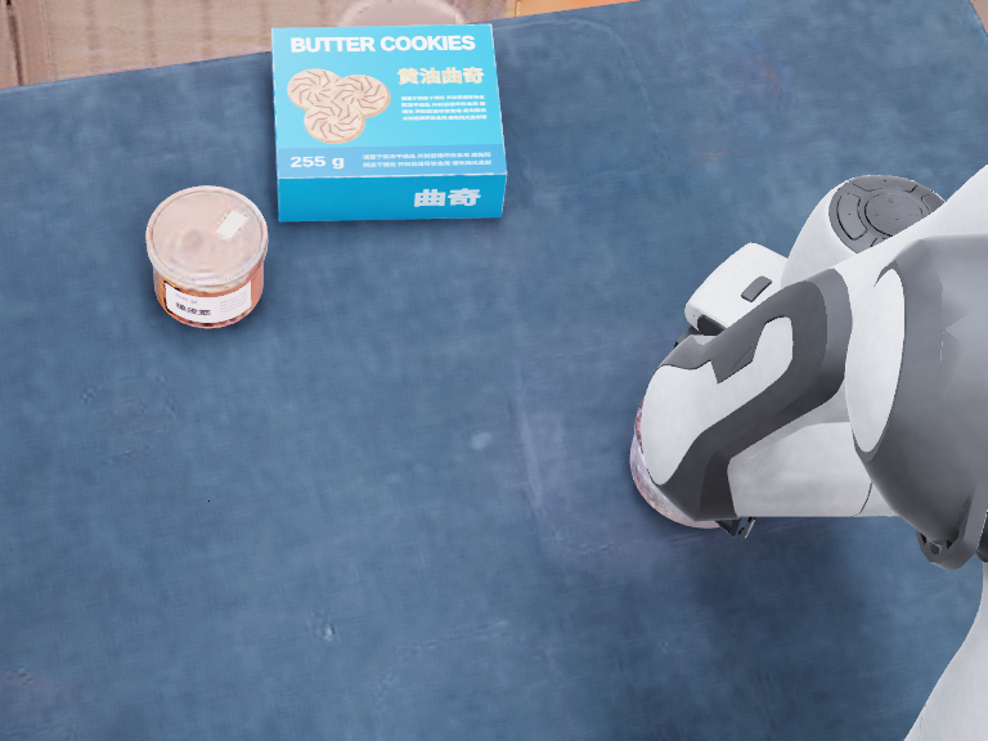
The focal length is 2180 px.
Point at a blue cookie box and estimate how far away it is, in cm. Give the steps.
Pixel: (398, 91)
Edge pixels: (274, 124), (501, 120)
Size in pixels = √((501 − 274)² + (124 − 120)²) = 227 px
Physical size ≈ 16.2 cm
Distance from the camera = focal length × physical size ÷ size in pixels = 2180 × 16.2 ÷ 227 = 155.6 cm
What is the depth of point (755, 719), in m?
1.41
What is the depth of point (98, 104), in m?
1.61
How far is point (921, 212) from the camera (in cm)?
116.6
